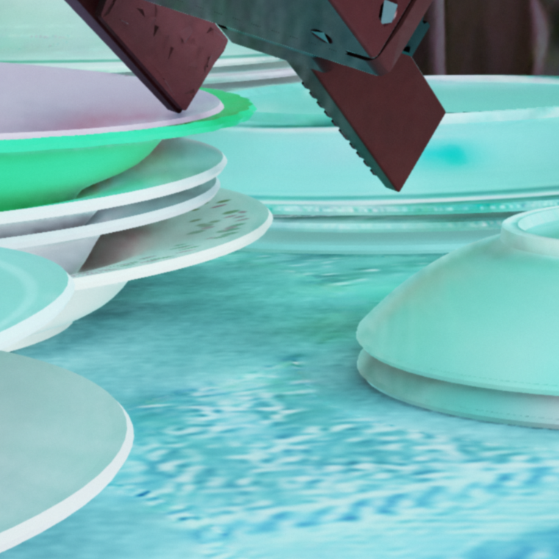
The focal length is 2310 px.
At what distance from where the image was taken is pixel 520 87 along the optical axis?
2.676 feet

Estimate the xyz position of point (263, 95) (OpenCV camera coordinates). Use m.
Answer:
(-0.006, -0.065, 0.816)

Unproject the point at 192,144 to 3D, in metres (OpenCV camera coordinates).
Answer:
(-0.023, -0.035, 0.606)

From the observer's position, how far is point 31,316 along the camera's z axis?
13.61 inches

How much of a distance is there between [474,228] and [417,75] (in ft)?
0.53

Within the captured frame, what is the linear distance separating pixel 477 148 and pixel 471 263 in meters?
0.21

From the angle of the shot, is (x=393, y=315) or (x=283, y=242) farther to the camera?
(x=283, y=242)

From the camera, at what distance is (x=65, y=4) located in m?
0.98

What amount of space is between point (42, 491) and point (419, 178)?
1.231 feet

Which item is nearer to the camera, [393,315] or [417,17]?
[417,17]

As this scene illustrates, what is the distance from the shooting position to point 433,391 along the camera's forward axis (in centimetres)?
46.8

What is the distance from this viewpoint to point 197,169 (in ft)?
1.82

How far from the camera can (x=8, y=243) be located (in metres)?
0.49

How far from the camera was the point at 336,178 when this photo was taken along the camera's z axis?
69.4cm

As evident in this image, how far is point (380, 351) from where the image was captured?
483mm

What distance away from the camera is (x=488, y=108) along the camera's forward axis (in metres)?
0.74

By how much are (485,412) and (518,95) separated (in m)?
0.35

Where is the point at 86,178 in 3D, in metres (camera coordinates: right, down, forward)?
(-0.044, -0.023, 0.528)

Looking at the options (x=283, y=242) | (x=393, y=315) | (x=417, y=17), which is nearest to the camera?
(x=417, y=17)

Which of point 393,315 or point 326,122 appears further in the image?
point 326,122

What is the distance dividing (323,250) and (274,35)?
0.24 metres

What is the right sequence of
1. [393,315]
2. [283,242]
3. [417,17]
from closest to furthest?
1. [417,17]
2. [393,315]
3. [283,242]

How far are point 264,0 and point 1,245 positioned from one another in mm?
99
